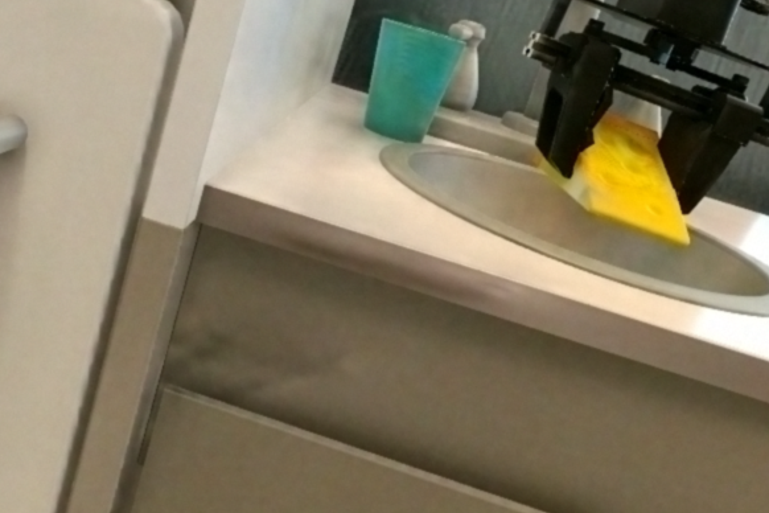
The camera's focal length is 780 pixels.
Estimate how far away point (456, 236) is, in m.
0.229
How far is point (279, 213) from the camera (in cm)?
20.9
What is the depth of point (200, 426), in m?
0.218
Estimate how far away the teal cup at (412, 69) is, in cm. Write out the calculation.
True size ~ 5.2 cm
Opposite edges: (392, 138), (425, 29)
Size in pixels = sqrt((425 - 392)**2 + (138 - 29)**2) = 114 px
Distance from the camera = focal length * true size / size in pixels = 780 * 5.2 / 114 = 35.6 cm
